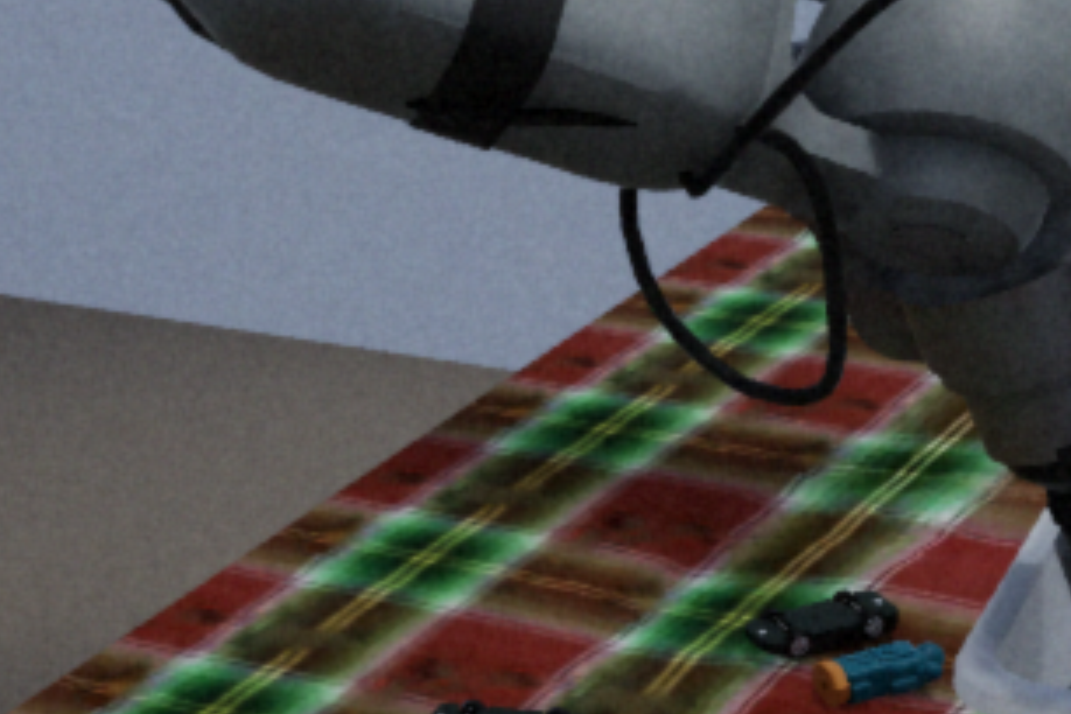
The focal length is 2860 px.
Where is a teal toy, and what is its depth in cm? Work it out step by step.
Location: (845, 680)
Edges: (815, 688), (944, 656)
Span in the image = √((944 − 815)² + (688 − 656)²) = 133 px
Actual span ≈ 5.5 cm
Depth = focal length × actual span ÷ span in the image = 2860 × 5.5 ÷ 133 = 118.3 cm
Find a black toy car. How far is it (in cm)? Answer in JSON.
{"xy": [869, 610], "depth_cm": 118.8}
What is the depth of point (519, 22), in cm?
78.4
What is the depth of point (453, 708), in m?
1.134
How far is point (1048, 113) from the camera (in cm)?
82.2
